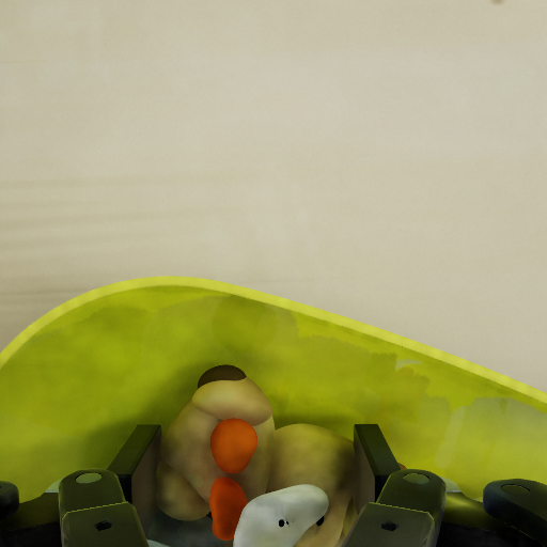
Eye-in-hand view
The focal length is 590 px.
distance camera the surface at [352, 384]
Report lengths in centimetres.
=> around 16.0 centimetres
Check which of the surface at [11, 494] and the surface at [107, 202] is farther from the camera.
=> the surface at [107, 202]
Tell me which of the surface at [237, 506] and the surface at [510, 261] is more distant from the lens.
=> the surface at [510, 261]
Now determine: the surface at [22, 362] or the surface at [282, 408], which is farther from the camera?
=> the surface at [282, 408]
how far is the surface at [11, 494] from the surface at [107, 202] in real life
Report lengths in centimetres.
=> around 11.8 centimetres
